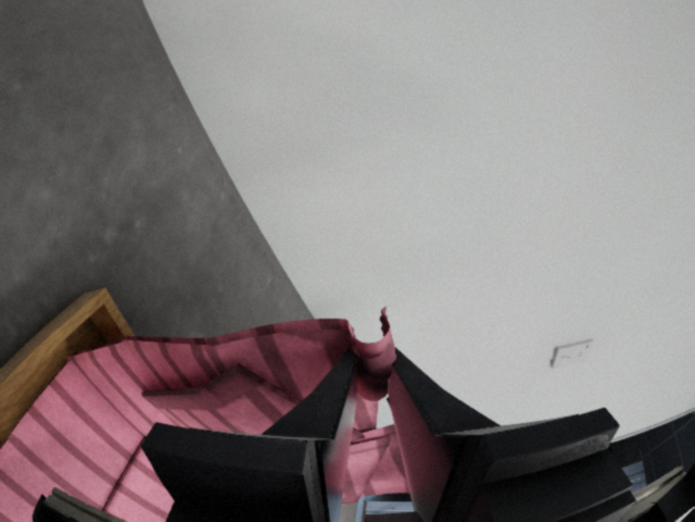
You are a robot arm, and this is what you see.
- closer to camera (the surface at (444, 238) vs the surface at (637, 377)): The surface at (444, 238)
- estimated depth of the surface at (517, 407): 75 cm
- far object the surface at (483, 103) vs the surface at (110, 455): The surface at (483, 103)
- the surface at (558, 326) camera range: 52 cm
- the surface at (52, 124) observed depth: 16 cm
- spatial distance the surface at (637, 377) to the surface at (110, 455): 115 cm
